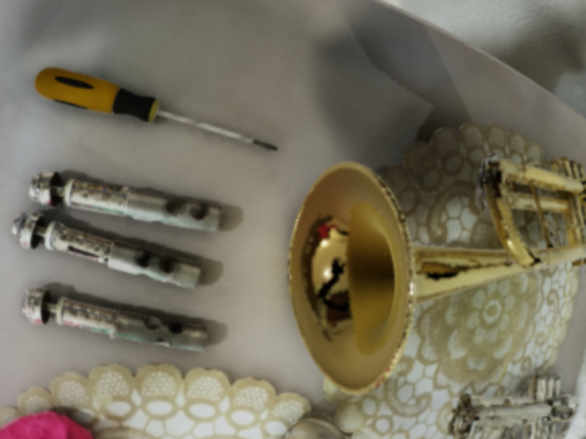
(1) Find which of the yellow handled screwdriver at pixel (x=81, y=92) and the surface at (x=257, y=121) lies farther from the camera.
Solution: the surface at (x=257, y=121)
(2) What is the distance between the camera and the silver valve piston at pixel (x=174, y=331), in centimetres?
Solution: ~21.7 centimetres
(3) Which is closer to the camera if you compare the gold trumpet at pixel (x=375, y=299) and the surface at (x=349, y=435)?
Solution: the gold trumpet at pixel (x=375, y=299)
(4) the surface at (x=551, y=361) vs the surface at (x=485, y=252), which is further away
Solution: the surface at (x=551, y=361)
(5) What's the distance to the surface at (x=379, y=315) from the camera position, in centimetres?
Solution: ~20.9 centimetres
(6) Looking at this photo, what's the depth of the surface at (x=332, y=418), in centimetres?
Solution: ~26.5 centimetres
